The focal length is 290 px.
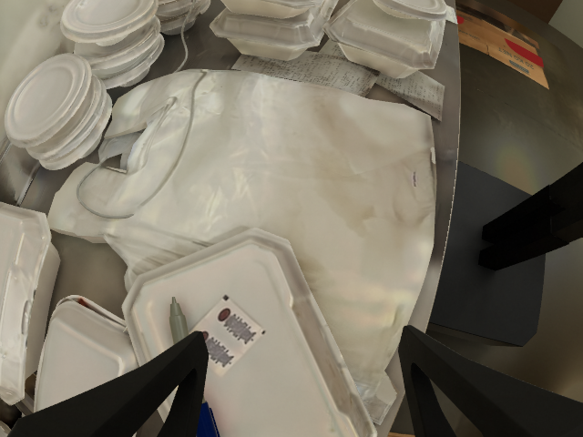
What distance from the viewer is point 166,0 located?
0.345 m

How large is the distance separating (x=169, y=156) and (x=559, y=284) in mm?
1733

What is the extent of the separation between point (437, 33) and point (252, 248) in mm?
427

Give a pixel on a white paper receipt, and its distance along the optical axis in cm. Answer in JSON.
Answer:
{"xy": [418, 95], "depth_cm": 36.9}

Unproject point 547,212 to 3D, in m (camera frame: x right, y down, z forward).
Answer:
(0.692, -0.016, 0.583)

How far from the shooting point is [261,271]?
21.5 centimetres

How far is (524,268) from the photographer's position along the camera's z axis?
831mm

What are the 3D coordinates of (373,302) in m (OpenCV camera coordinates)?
(0.078, 0.081, 0.267)

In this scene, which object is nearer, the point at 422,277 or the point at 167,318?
the point at 167,318

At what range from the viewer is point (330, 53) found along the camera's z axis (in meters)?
0.398

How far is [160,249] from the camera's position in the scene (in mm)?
269

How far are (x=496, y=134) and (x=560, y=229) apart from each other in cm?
111.9

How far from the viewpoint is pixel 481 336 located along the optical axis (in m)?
0.763

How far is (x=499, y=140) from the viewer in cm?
131.6

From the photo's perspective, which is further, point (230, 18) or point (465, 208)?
point (465, 208)

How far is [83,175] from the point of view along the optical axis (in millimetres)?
302

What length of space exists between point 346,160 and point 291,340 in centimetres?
20.3

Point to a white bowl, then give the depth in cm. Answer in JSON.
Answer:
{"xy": [23, 124], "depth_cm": 23.2}
